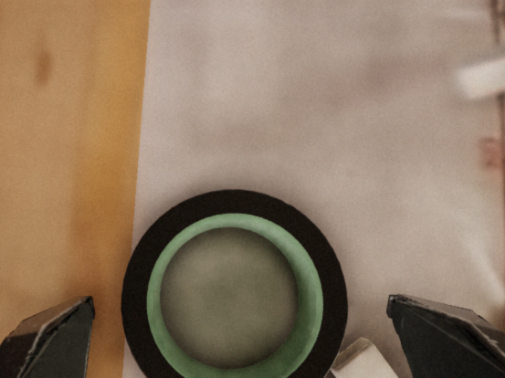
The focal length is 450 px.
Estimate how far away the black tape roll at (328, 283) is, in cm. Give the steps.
Physical span ≈ 5.3 cm
Edge pixels: (121, 291), (347, 291)
Apparent span = 347 - 121 = 226 px
Distance = focal length * physical span / apparent span = 450 * 5.3 / 226 = 10.6 cm
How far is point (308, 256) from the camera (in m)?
0.106
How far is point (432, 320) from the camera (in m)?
0.084
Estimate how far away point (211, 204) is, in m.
0.108
